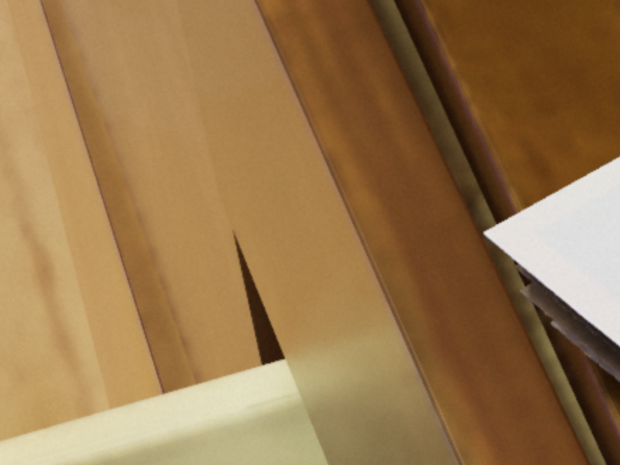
**From the camera's point of view, which is nearer: pixel 385,323 or pixel 19,416?**
pixel 385,323

**What's the distance to pixel 154,57 from the camera position? Measure in metres. Number only.**
0.925

**Of pixel 414,460 and pixel 228,100, which has the smaller depth?**
pixel 414,460

